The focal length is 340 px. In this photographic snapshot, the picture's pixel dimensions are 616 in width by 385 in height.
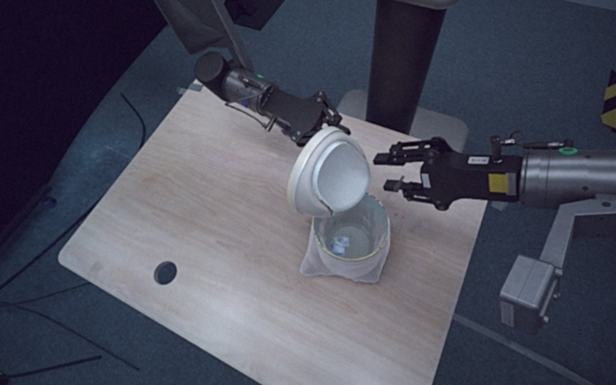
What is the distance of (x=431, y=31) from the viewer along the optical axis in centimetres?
62.3

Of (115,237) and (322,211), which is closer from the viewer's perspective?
(322,211)

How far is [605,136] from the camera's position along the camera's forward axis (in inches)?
55.23

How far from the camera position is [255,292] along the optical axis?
2.210 feet

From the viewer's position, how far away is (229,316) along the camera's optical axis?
65.8 cm

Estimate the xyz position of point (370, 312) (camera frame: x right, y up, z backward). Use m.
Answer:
(0.118, -0.226, -0.638)

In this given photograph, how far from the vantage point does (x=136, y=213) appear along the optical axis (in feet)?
2.541

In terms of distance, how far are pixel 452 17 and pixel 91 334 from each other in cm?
218.9

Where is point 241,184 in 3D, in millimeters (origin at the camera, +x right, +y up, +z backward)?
(-155, 19, -783)

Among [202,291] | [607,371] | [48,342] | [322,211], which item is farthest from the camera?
[48,342]

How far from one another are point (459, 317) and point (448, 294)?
24.53 inches

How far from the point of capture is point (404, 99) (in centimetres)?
77.7

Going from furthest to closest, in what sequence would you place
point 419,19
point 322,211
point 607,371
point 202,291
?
1. point 607,371
2. point 202,291
3. point 419,19
4. point 322,211

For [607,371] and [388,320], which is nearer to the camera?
[388,320]

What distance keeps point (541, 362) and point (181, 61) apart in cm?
203.3

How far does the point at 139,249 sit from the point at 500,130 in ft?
4.769

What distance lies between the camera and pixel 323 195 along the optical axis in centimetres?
45.3

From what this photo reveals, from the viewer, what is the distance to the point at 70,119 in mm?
1589

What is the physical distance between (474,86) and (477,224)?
1.129 m

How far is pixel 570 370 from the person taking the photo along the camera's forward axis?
1.064 m

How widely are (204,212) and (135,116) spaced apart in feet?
3.900

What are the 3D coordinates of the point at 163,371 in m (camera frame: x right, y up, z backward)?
(-0.499, -0.618, -1.169)

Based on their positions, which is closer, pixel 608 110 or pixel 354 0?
pixel 608 110
